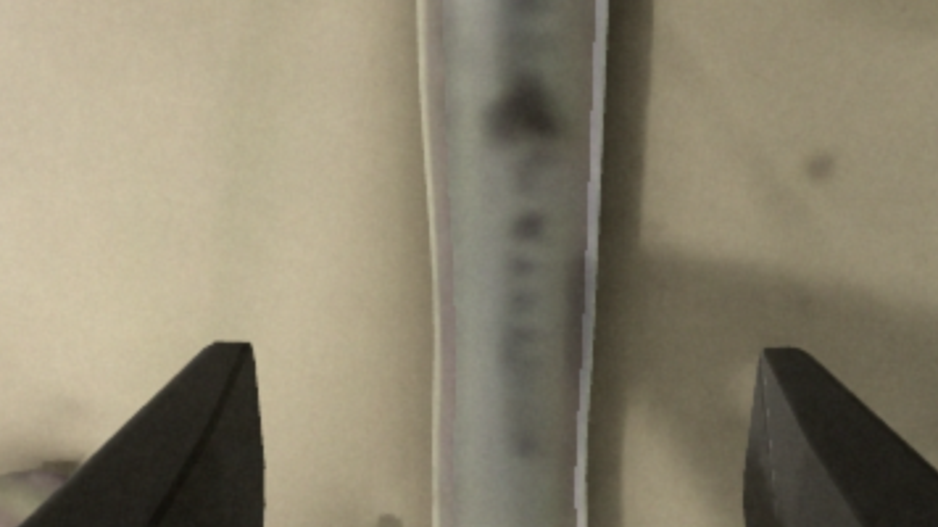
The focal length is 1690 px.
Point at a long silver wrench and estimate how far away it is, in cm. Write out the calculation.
Pixel: (512, 214)
Opposite edges: (427, 196), (600, 202)
Size in pixels = sqrt((600 - 427)^2 + (202 - 196)^2) = 173 px
Real size: about 1.6 cm
Distance = focal length * real size / size in pixels = 1690 * 1.6 / 173 = 15.6 cm
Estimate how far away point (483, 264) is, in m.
0.161
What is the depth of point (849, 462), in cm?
9.4
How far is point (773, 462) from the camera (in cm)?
10.9
